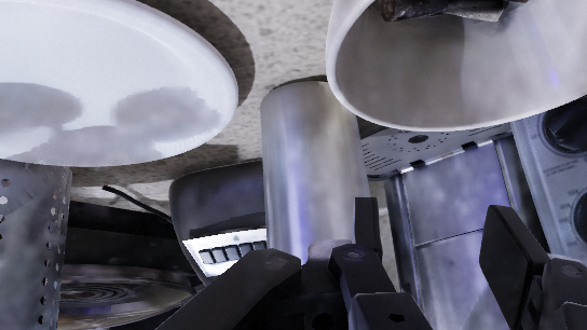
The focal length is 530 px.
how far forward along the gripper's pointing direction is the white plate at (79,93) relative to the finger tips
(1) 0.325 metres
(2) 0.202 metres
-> (2) 0.202 metres
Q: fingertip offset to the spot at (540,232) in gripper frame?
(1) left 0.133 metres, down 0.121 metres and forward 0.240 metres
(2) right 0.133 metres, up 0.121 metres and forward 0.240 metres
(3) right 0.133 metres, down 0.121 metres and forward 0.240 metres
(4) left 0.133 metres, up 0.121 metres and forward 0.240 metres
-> (3) right 0.133 metres, down 0.121 metres and forward 0.240 metres
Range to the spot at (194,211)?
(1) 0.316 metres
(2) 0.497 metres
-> (2) 0.497 metres
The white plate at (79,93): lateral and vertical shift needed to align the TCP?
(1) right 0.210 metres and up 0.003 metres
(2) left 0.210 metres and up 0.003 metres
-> (2) left 0.210 metres and up 0.003 metres
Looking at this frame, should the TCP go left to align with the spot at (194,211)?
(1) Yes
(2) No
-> (1) Yes
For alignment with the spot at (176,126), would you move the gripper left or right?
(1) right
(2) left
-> (2) left
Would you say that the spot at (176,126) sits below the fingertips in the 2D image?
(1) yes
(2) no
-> (2) no
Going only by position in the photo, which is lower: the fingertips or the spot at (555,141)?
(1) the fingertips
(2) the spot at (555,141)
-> (1) the fingertips
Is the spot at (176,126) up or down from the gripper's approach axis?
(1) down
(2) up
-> (1) down
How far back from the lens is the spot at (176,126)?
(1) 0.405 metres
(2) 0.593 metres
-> (1) 0.405 metres
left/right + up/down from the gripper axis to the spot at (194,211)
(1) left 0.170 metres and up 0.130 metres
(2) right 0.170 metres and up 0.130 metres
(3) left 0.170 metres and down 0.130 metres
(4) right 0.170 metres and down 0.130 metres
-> (3) left 0.170 metres and down 0.130 metres
